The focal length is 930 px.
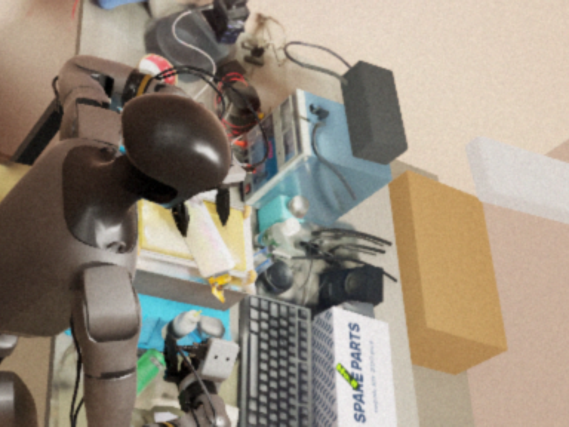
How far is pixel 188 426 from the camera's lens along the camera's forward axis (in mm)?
1290

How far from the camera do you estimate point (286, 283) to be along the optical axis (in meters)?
1.699

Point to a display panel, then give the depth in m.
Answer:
[208, 258], 1.512 m

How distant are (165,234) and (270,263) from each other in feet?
0.732

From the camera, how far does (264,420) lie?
1.557 m

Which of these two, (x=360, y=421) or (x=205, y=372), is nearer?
(x=205, y=372)

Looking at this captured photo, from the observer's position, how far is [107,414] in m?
1.136

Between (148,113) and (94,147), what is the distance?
191 millimetres

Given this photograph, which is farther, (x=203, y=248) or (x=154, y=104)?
(x=203, y=248)

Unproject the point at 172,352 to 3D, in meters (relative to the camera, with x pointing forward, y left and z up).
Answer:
(1.426, 0.172, -0.213)

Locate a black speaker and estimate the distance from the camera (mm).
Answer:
(329, 294), 1777 mm

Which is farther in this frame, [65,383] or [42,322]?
[65,383]

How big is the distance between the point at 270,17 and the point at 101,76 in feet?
2.074

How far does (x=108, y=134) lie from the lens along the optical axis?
1256mm

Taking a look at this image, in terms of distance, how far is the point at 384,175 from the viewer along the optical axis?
1.752 metres

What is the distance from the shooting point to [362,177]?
173.8cm

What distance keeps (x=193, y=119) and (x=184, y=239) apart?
18.23 inches

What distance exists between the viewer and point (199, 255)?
4.934ft

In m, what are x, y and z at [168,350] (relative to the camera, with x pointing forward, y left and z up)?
(1.429, 0.179, -0.211)
